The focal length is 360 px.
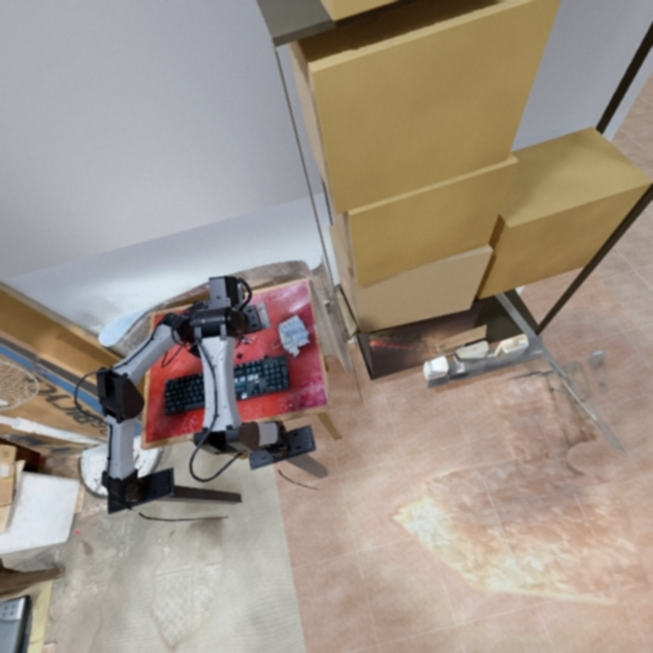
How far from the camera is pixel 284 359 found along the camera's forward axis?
48.49 inches

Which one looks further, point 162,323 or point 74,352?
point 74,352

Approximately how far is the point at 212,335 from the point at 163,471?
654 millimetres

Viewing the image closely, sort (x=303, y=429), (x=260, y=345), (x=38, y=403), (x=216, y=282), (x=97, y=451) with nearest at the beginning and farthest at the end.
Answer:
1. (x=216, y=282)
2. (x=303, y=429)
3. (x=260, y=345)
4. (x=38, y=403)
5. (x=97, y=451)

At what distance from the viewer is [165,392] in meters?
1.230

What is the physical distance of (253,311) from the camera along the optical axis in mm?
882

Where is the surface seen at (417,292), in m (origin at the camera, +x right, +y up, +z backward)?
(0.290, 0.108, -1.129)

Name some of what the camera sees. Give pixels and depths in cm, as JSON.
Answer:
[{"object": "white pedestal fan", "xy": [95, 461], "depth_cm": 198.8}, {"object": "black keyboard", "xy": [268, 379], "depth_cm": 119.4}, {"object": "cardboard carton", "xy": [372, 300], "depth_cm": 112.5}, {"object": "blue-grey cloth rag", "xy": [294, 332], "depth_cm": 123.8}]

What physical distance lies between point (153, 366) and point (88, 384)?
16.04 inches

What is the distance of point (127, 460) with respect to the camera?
984mm

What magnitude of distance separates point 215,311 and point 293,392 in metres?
0.563

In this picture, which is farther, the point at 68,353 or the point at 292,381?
the point at 68,353

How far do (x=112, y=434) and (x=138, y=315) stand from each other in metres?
0.684

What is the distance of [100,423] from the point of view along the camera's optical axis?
183.7 cm

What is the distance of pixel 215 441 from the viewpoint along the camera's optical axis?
2.405ft

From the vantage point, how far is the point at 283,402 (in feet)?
3.894

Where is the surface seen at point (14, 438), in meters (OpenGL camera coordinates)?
(-1.581, -0.567, -1.804)

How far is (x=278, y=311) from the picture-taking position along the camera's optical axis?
135.7 cm
